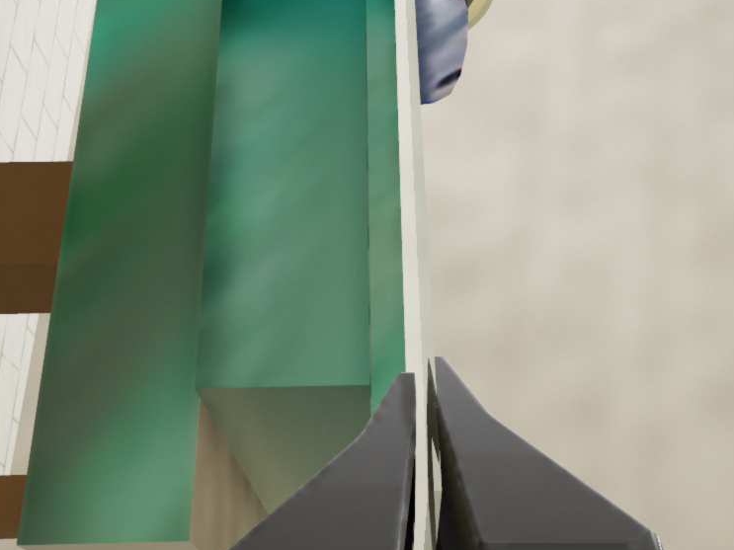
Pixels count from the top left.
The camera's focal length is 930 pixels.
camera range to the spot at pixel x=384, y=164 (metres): 0.264
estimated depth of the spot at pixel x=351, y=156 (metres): 0.279
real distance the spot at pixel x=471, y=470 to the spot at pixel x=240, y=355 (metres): 0.147
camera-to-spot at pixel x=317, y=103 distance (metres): 0.288
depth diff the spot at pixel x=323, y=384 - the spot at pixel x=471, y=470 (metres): 0.135
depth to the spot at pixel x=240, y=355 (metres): 0.252
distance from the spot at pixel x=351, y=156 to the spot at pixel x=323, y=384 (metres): 0.072
